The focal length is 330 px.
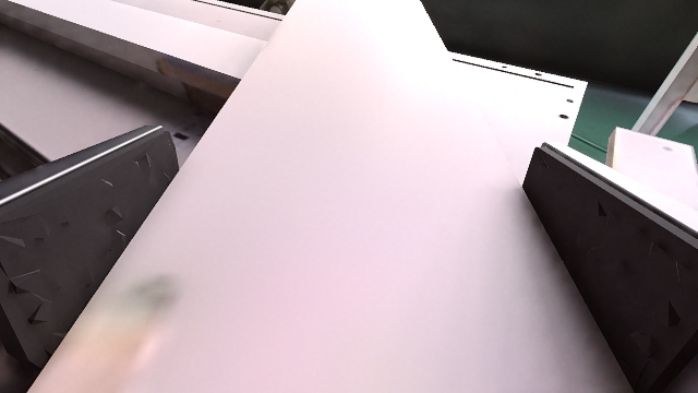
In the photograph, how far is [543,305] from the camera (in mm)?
54

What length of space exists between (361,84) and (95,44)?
288mm

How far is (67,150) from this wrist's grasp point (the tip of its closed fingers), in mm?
214

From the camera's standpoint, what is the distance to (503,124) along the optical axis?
0.773ft

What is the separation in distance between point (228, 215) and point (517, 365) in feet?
0.187

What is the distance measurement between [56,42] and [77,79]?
0.102 m

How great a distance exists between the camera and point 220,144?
8.7 cm

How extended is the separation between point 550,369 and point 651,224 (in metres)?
0.024

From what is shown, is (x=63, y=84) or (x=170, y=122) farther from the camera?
(x=63, y=84)

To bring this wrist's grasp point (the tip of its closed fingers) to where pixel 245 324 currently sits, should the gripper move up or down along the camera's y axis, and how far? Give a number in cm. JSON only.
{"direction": "down", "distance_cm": 2.2}

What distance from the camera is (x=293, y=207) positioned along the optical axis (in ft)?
0.229

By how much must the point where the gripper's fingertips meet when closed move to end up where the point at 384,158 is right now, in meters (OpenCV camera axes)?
(0.009, -0.007, 0.004)

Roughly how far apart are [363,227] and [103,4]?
408 mm

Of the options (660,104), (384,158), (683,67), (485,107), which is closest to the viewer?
(384,158)

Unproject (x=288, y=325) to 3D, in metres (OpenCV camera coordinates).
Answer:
(-0.009, 0.020, 0.051)

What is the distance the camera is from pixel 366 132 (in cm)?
9.3

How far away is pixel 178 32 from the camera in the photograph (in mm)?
265

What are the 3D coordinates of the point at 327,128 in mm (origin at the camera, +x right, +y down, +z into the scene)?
(-6, -20, 94)

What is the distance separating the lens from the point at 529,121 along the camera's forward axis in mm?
240

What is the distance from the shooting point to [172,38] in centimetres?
25.3

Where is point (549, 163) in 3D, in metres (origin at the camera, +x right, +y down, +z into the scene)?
(0.042, -0.007, 0.068)

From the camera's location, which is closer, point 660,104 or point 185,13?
point 185,13

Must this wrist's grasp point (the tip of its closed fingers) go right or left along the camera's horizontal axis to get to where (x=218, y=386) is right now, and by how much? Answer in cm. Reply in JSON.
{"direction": "left", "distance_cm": 1.8}

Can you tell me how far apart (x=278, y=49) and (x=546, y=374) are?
0.143m

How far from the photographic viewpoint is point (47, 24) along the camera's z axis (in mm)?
311

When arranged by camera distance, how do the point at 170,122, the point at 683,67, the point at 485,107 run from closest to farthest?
the point at 170,122 < the point at 485,107 < the point at 683,67

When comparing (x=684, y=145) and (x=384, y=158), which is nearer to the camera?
(x=384, y=158)
